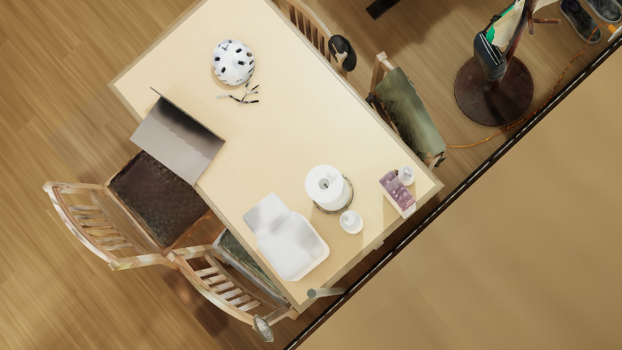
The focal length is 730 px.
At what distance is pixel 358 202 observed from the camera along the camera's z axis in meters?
2.89

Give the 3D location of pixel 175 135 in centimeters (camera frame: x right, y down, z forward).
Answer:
(-56.2, -16.3, 302.0)

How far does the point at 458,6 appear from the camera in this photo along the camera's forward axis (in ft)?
12.28

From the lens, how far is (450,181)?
11.870 ft

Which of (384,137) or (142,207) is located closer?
(384,137)

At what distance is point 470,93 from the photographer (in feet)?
11.96

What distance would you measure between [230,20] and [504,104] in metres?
1.44

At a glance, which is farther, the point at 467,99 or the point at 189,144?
the point at 467,99

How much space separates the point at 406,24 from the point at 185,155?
1.44m

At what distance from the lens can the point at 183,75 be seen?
3.07 meters

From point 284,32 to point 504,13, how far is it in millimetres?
886

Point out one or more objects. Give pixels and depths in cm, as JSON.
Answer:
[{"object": "chair", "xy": [144, 181], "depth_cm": 335.2}, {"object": "open laptop", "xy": [179, 140], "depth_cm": 301.5}, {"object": "green cloth", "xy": [412, 107], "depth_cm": 280.0}, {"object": "dark bag", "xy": [492, 65], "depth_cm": 306.5}, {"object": "white container", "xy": [277, 233], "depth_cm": 268.5}]

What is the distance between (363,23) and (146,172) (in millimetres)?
1362

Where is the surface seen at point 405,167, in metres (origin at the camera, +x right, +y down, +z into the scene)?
(0.353, -0.029, 2.731)

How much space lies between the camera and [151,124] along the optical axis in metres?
3.04

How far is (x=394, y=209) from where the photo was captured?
112.85 inches

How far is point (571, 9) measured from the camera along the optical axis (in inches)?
140.58
